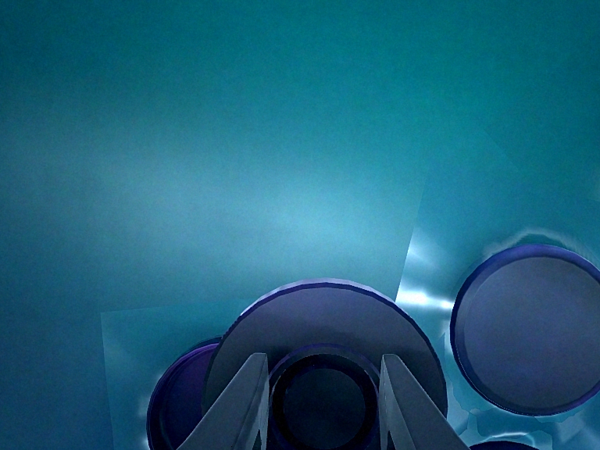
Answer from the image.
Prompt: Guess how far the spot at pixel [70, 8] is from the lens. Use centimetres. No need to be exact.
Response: 20 centimetres.

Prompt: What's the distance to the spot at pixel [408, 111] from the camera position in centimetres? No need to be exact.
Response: 19 centimetres.

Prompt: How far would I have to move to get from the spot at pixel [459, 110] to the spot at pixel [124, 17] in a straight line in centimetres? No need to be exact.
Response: 13 centimetres.

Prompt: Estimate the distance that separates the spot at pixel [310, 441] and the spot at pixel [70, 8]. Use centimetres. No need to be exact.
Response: 18 centimetres.

